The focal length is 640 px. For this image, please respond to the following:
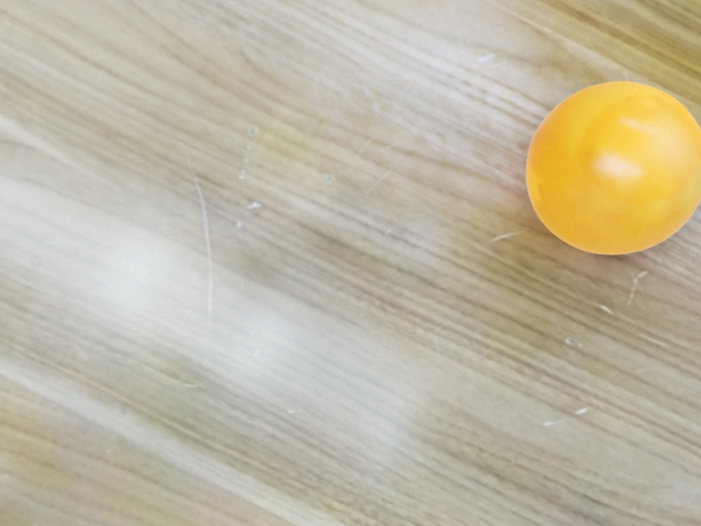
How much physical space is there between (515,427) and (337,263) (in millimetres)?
123

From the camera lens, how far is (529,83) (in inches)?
12.81

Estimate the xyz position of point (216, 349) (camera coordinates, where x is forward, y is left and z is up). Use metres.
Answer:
(0.321, 0.067, -0.043)

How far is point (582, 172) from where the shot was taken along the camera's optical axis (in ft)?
0.839

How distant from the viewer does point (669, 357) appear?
32.2 centimetres

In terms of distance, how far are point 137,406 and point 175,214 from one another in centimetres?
9.7

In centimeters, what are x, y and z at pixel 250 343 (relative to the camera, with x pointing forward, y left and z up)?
(32.1, 5.0, -4.0)

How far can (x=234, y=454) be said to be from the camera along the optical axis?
12.59 inches

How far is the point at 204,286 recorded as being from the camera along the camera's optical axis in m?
0.322

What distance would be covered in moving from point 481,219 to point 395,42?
0.101m

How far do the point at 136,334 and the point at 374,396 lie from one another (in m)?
0.123

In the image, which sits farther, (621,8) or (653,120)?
(621,8)

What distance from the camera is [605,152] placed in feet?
0.822

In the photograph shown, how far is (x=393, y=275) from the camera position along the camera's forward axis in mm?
322

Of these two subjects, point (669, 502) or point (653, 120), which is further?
point (669, 502)

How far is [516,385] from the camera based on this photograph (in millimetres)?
321

